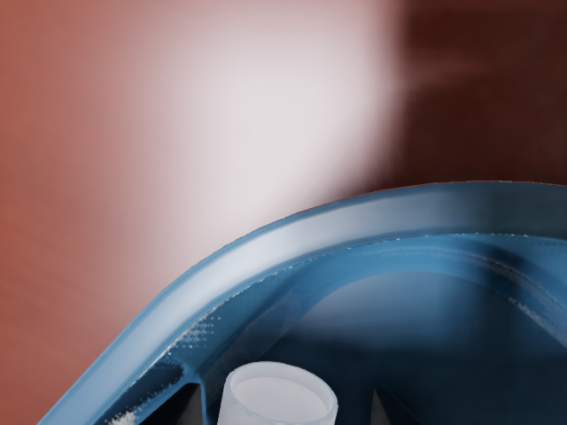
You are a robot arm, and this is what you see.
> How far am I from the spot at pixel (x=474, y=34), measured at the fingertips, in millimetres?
Approx. 88 millimetres
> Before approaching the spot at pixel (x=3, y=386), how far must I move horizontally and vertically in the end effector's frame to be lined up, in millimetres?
Left 75 millimetres; down 11 millimetres
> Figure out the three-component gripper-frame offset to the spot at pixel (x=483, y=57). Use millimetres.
Right 39 millimetres; up 73 millimetres; forward 19 millimetres
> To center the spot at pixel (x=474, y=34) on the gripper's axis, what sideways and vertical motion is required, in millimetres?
Right 37 millimetres; up 77 millimetres
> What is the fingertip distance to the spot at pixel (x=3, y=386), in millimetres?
Approx. 78 millimetres
